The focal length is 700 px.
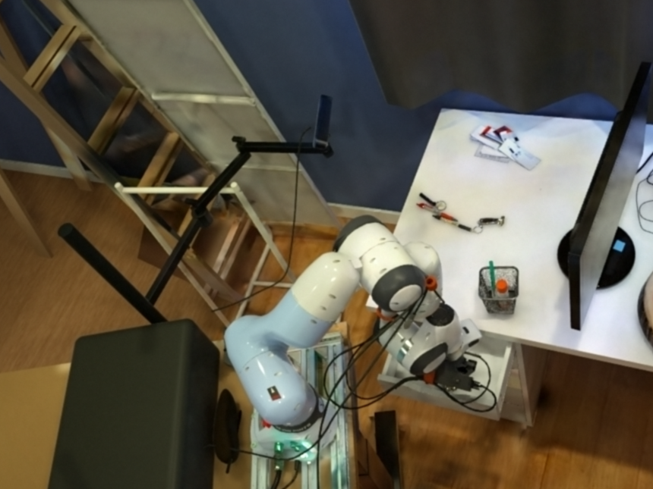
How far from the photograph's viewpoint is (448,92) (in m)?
2.249

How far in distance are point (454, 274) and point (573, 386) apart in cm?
79.9

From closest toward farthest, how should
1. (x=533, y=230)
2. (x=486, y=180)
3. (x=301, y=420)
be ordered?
(x=301, y=420), (x=533, y=230), (x=486, y=180)

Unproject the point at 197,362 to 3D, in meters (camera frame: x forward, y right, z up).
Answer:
(1.785, -0.329, -0.299)

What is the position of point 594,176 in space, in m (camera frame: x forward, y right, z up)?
(1.581, 0.600, 0.153)

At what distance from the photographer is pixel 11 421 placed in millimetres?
2036

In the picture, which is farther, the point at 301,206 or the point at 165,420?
the point at 301,206

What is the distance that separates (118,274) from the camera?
170.1cm

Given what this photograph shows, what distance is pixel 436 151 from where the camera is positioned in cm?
221.9

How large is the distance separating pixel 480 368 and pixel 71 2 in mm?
1598

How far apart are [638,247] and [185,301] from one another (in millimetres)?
1928

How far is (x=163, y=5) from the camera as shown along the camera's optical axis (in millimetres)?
1975

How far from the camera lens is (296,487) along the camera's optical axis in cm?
169.8

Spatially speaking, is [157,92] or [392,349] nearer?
[392,349]

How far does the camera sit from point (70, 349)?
10.290ft

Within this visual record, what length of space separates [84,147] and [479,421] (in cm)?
168.5

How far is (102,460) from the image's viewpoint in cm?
164.5
